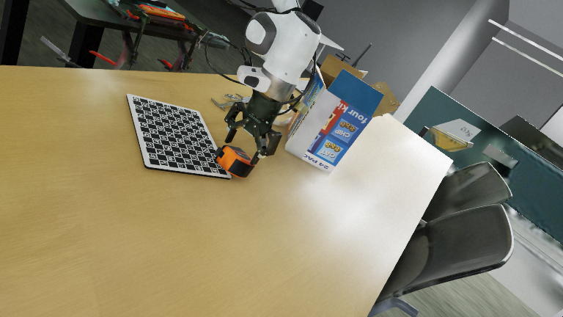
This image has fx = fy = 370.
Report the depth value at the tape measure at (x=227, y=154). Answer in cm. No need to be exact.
87 cm
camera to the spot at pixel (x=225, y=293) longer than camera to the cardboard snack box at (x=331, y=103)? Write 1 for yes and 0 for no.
0
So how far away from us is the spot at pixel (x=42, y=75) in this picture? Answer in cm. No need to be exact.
84 cm
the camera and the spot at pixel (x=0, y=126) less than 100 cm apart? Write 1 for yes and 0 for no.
1
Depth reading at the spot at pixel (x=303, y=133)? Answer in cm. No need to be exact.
114 cm
